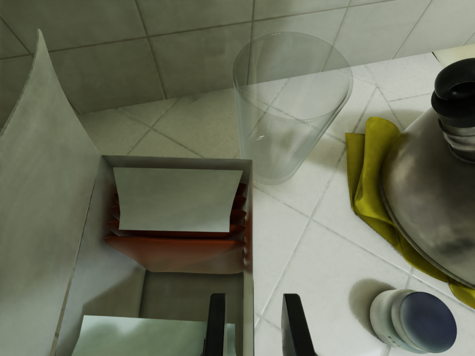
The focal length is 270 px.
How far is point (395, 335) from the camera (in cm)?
21.4
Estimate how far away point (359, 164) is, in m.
0.312
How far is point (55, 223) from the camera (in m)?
0.123
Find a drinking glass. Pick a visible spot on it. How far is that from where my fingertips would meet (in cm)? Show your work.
Where the fingertips would meet: pixel (253, 310), depth ≈ 12.1 cm
Drinking glass: pixel (287, 80), depth ≈ 24.8 cm
Forward = object depth − fingertip depth = 24.8 − 12.1 = 12.7 cm
Right of the fingertips ≈ 3.9 cm
Down from the fingertips ≈ -15.1 cm
Distance = √(forward² + right² + down²) = √(12.7² + 3.9² + (-15.1)²) = 20.1 cm
